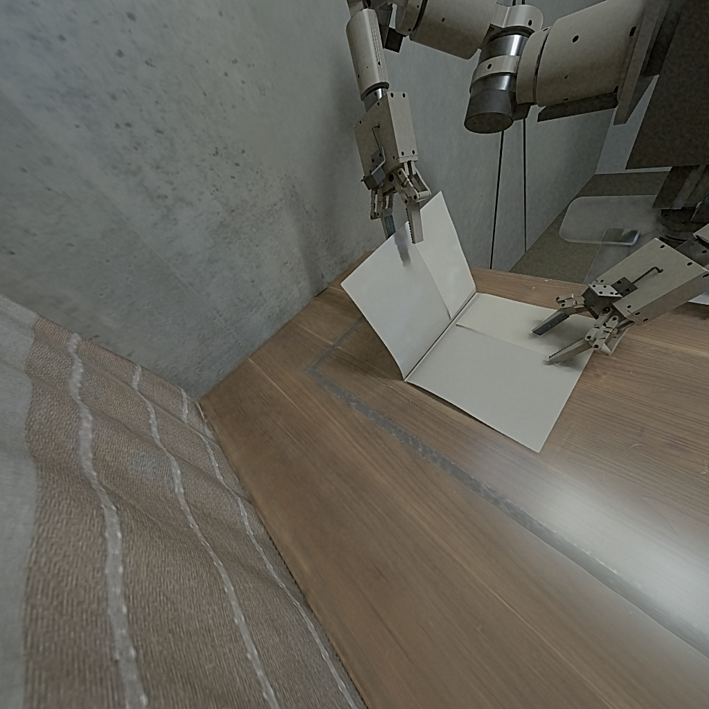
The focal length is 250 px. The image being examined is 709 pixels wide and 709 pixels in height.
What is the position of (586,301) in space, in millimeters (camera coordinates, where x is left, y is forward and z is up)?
(-346, 375, 79)

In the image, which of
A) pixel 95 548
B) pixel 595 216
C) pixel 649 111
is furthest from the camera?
pixel 595 216

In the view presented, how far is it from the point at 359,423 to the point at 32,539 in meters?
0.39

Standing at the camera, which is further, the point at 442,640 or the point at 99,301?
the point at 99,301

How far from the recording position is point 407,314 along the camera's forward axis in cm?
47.2

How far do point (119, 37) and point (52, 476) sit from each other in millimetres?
648

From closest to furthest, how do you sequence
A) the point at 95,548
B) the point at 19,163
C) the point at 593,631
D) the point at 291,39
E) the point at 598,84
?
the point at 95,548
the point at 593,631
the point at 19,163
the point at 598,84
the point at 291,39

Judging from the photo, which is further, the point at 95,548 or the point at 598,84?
the point at 598,84

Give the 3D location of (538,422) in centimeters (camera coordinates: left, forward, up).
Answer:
(-28.4, 38.8, -10.4)

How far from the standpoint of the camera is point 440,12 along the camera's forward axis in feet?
1.54

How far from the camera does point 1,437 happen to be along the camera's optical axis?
231 millimetres

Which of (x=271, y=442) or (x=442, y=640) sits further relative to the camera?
(x=271, y=442)

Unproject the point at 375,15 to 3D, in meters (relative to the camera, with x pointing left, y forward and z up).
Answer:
(-0.027, 0.326, 0.440)

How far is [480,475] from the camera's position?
0.37 metres

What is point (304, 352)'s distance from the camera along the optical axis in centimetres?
67.2

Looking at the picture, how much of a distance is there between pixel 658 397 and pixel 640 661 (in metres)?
0.31

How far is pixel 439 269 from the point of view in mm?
508

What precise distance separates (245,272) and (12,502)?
0.57 meters

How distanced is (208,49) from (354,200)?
0.43 m

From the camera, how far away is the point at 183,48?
1.470ft

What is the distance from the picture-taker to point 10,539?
177 mm

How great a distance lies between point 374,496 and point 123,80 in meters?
0.80

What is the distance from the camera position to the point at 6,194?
15.38 inches
